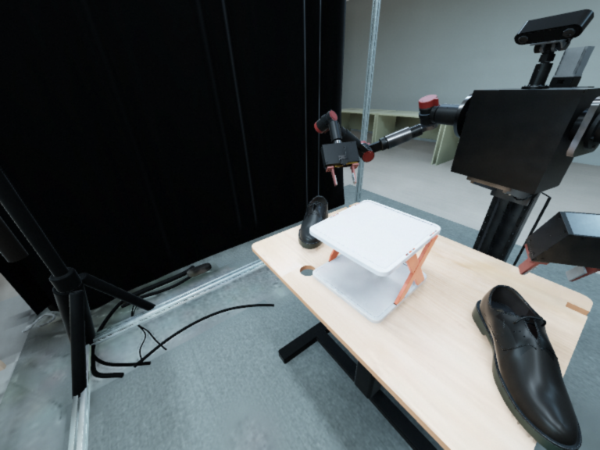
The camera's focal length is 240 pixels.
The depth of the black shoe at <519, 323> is 0.44 metres.
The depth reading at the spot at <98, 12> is 1.13 metres.
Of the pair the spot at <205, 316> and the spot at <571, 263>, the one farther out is the spot at <205, 316>.
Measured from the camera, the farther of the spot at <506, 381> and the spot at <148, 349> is the spot at <148, 349>.
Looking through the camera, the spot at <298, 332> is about 1.38 metres away.
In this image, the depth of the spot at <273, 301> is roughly 1.59 metres.
